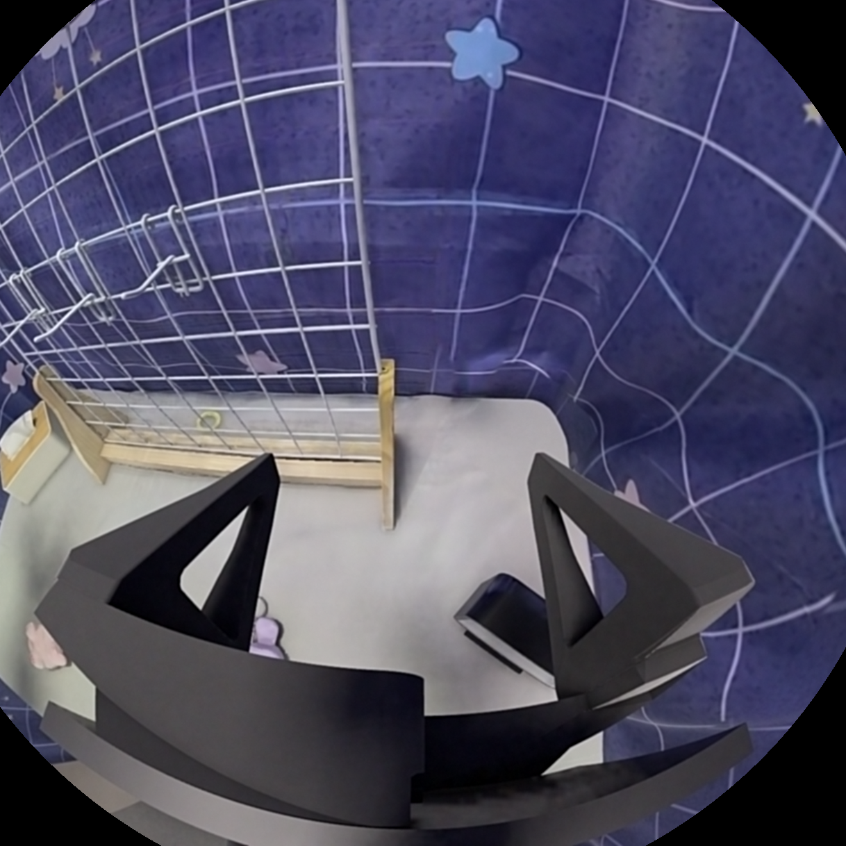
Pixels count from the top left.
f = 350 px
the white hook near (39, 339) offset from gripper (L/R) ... 24.0 cm to the left
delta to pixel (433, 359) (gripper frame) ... 3.1 cm to the right; 9.6 cm down; 29.5 cm forward
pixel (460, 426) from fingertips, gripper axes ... 7.3 cm to the right; 19.4 cm down; 29.5 cm forward
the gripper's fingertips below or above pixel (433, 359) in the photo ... Below
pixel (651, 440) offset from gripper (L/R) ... 23.0 cm to the right
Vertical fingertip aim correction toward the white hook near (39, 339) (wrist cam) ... Up
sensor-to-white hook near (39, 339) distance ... 13.6 cm
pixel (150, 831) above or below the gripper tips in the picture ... Below
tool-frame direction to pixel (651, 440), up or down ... Down
